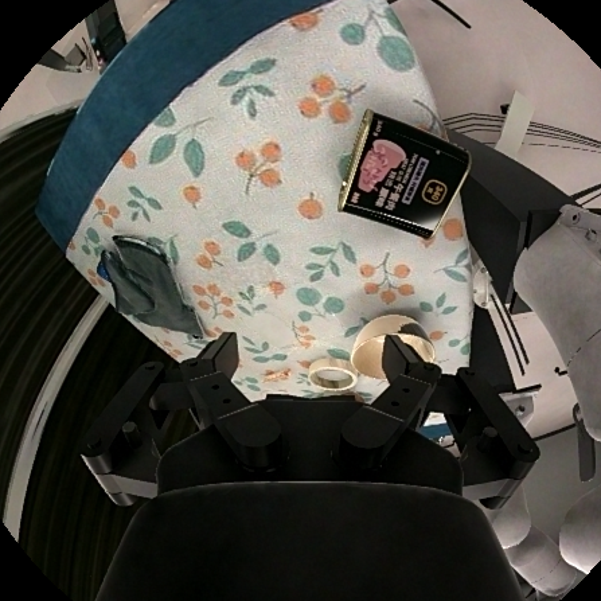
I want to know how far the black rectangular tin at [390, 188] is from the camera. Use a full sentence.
Seen from the camera, the black rectangular tin at [390, 188] lies at a depth of 177 millimeters.

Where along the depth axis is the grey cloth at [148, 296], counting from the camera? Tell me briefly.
The grey cloth at [148, 296] sits 377 millimeters from the camera.

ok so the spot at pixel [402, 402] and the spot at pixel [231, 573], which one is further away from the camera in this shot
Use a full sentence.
Comparing how far the spot at pixel [402, 402] and the spot at pixel [231, 573] are from the camera, the farther is the spot at pixel [402, 402].

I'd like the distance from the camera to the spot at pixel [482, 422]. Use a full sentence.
From the look of it, the spot at pixel [482, 422] is 65 millimeters from the camera.

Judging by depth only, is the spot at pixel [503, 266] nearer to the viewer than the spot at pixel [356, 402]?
no

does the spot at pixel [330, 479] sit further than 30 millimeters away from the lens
yes

